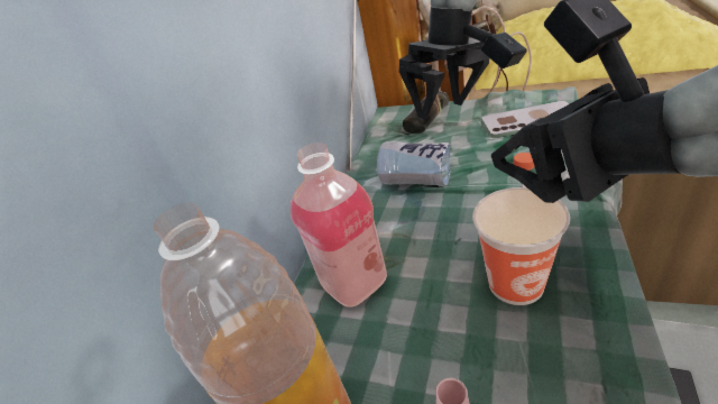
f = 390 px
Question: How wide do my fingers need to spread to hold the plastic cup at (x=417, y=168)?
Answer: My estimate is 64 millimeters.

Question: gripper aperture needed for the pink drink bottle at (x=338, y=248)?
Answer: Close to 91 millimeters.

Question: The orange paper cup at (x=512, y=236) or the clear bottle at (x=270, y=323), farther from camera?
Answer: The orange paper cup is the farther one.

